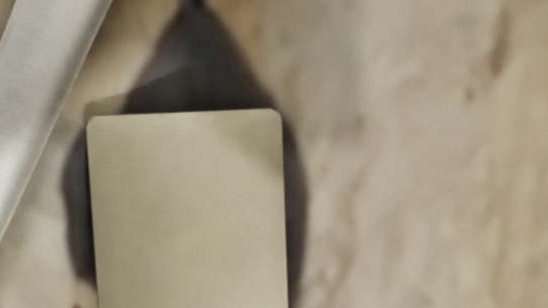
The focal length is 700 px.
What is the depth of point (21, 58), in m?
0.13
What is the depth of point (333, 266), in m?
0.15
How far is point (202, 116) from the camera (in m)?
0.14
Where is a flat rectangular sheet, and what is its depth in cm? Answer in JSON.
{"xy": [155, 220], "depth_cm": 14.4}
